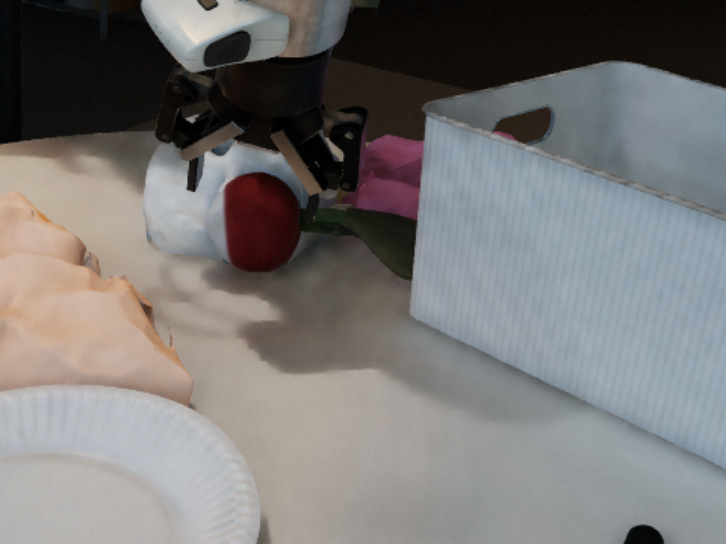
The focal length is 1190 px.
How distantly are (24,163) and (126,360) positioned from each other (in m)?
0.44

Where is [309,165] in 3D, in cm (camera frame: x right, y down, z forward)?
(-3.8, -7.6, 84.5)

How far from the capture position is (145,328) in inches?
28.82

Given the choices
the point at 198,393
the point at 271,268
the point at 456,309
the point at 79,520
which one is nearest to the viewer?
the point at 79,520

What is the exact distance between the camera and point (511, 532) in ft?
2.17

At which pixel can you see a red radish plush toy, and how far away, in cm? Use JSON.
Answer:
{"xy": [263, 238], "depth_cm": 90.6}

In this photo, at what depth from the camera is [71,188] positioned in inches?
41.40

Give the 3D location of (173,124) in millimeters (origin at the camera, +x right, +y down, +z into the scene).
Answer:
(-135, -105, 848)

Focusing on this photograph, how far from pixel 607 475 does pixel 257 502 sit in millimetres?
228

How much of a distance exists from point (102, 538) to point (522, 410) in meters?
0.30

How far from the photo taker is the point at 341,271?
37.61 inches

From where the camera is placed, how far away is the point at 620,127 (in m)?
1.05

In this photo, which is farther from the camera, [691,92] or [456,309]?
[691,92]

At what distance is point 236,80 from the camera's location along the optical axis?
2.566 ft

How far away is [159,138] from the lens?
85.9 cm

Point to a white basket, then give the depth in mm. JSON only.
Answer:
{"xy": [720, 253], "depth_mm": 708}

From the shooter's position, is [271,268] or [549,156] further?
[271,268]

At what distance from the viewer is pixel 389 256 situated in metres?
0.94

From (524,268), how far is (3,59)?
88.1 centimetres
